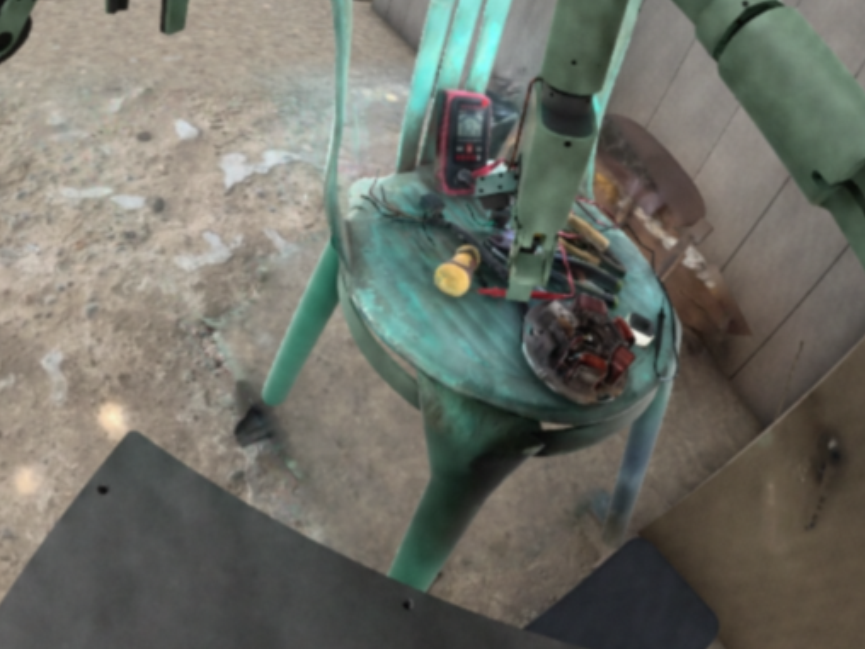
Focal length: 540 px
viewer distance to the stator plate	523 millimeters
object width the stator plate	119 millimeters
